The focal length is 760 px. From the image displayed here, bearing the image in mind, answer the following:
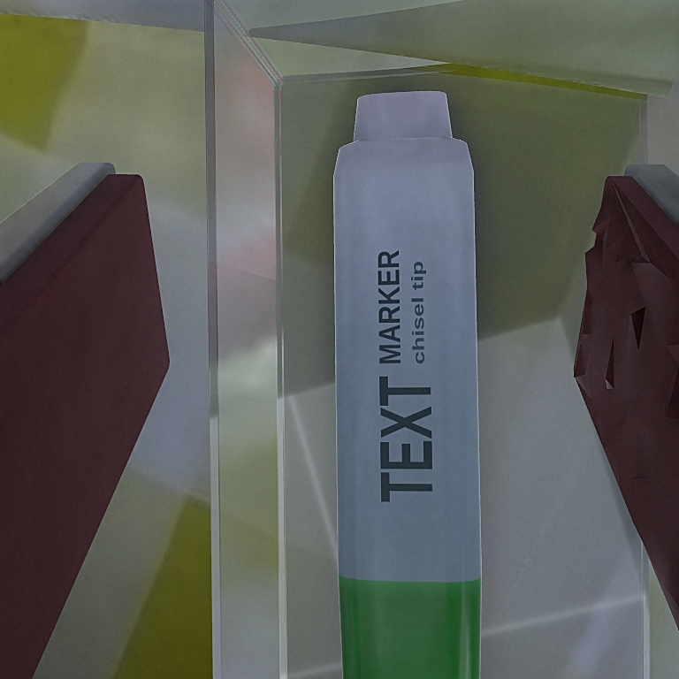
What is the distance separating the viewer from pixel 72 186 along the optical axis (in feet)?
0.212

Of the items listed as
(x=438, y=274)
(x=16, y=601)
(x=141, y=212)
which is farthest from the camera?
(x=438, y=274)

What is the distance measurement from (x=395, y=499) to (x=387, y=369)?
0.075ft

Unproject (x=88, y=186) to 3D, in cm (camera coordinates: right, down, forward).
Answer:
(-2.2, -1.3, 6.5)

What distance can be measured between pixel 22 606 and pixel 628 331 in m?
0.048

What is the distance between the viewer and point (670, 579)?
5.1cm

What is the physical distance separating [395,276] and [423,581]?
0.053 meters

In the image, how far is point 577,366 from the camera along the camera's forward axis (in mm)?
74

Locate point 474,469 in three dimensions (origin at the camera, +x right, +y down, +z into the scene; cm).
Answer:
(2.4, 2.3, 13.2)

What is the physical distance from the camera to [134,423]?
6.9cm

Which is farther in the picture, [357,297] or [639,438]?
[357,297]

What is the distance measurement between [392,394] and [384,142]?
0.044m

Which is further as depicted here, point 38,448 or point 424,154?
point 424,154

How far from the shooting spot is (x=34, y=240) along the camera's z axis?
0.055m

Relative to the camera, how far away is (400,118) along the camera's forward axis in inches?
5.24

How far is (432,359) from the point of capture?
131 millimetres

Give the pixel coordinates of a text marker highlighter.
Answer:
(424,577)

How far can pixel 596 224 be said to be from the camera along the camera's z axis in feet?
0.224
